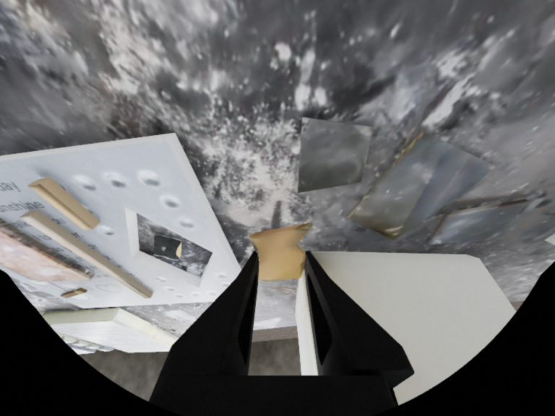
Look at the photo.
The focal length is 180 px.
Give me the depth of the short wooden stick located at <66, 208>.
13.1 cm

So how far away from us is the thin wooden stick located at <44, 224> in this picture?
14.7 cm

At what distance from the camera does the spot at <159, 195> appear?
13.5 cm

So how far away from us is the thin grey slab located at <424, 170> in this picture?
13.1 cm

For this image, determine the depth of the pink marbled slab located at <43, 266>.
18.7 cm

